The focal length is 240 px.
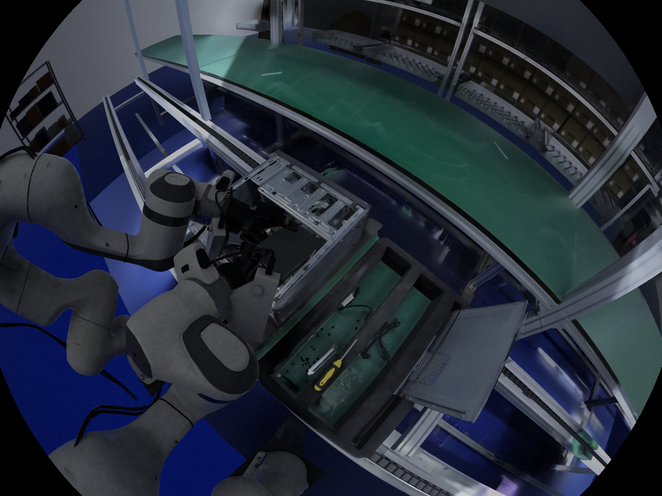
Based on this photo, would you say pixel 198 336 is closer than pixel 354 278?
Yes

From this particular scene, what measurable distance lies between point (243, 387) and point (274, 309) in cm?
26.9

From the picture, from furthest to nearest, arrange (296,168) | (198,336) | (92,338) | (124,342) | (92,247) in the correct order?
(296,168) → (124,342) → (92,338) → (92,247) → (198,336)

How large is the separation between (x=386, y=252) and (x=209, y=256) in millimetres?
566

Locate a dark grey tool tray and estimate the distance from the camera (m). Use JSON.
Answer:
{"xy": [367, 262], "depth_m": 0.749}

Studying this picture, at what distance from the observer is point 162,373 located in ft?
0.67

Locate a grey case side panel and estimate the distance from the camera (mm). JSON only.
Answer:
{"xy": [469, 349], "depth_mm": 515}

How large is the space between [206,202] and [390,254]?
59.3 centimetres

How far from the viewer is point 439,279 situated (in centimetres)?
73.3

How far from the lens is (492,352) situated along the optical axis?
43.9 centimetres

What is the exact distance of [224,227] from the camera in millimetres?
395

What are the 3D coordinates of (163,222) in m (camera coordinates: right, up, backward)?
(-0.279, 0.042, -0.334)

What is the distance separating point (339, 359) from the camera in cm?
59.6

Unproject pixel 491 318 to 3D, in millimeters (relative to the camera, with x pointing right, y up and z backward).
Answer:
(433, -189, -535)

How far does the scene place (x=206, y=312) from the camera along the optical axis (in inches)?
11.30

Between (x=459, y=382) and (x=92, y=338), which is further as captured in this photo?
(x=459, y=382)

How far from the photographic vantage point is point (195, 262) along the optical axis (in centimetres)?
31.6

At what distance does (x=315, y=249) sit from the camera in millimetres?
562

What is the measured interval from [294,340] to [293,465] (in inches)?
14.63
